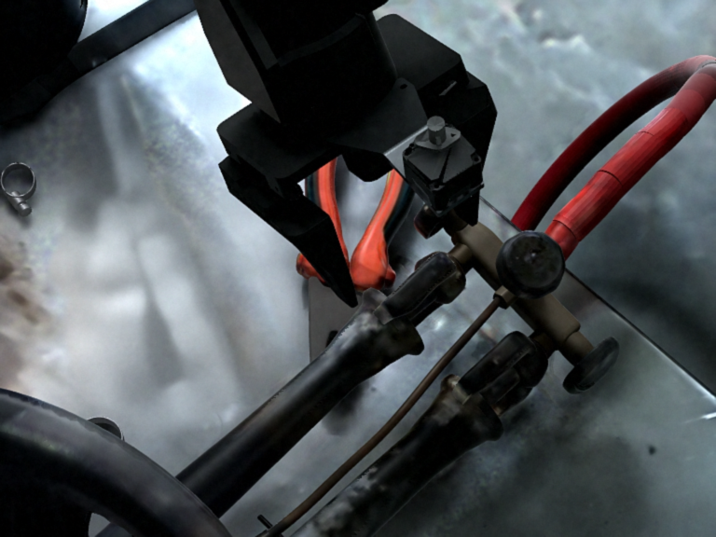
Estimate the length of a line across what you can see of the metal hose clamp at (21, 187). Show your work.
Physical span: about 1.8 cm
Opposite edges: (7, 197), (35, 178)
Span in pixels = sqrt((35 - 7)^2 + (197 - 178)^2) = 34 px
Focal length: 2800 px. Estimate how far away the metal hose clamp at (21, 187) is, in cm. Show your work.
Distance = focal length * physical span / span in pixels = 2800 * 1.8 / 34 = 148.2 cm
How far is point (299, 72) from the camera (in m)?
1.208
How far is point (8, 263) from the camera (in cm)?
145.8
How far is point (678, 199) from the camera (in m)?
1.946
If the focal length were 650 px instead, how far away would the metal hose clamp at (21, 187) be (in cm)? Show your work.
Distance = focal length * physical span / span in pixels = 650 * 1.8 / 34 = 34.4 cm
